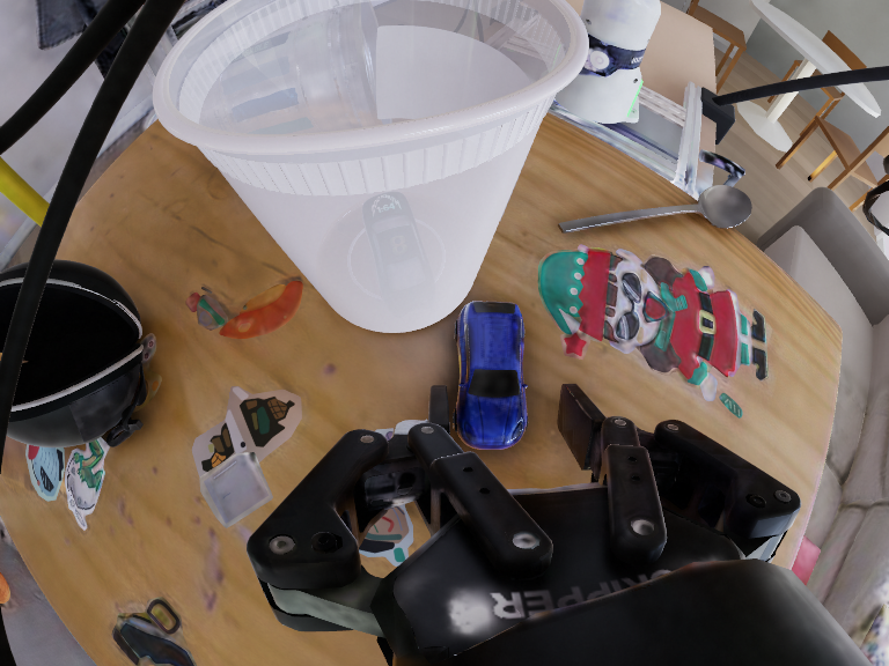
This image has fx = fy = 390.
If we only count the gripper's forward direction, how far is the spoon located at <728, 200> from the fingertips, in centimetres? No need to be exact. 8 centimetres.
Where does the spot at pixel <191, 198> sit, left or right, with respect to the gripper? Left.
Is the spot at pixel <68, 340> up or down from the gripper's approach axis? Up.
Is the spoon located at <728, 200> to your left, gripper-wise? No.
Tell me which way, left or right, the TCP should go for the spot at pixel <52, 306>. Left.
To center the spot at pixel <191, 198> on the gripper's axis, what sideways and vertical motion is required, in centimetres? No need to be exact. Left: 20 centimetres; up: 11 centimetres.
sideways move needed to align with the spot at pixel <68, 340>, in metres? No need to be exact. Left: 0.28 metres.
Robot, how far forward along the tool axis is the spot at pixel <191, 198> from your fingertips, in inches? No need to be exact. 3 inches.
